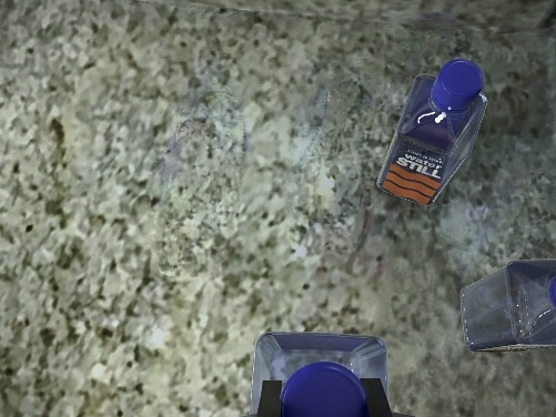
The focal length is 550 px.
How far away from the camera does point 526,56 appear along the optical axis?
578mm

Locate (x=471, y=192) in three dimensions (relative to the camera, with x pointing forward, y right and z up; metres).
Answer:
(0.536, 0.192, 0.016)

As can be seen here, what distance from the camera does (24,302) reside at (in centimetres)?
52.4

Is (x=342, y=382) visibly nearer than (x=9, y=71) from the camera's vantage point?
Yes

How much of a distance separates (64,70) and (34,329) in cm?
27.1

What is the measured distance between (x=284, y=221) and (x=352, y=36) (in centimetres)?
22.0

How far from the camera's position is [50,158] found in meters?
0.567

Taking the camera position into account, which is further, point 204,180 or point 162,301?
point 204,180

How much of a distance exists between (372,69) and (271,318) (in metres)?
0.282

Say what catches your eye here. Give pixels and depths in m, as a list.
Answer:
- water bottle (492, 317): 0.413 m

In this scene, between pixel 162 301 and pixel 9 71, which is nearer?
pixel 162 301

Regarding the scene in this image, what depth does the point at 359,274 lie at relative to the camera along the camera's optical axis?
1.696 feet

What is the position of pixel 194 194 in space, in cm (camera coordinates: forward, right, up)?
(54.8, -8.2, 1.3)

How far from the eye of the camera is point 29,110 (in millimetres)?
584

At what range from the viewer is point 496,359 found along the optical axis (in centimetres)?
48.7

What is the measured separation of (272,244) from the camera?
53.0 centimetres

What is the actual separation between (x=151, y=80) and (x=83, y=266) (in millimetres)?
206

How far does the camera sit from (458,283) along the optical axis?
20.06 inches
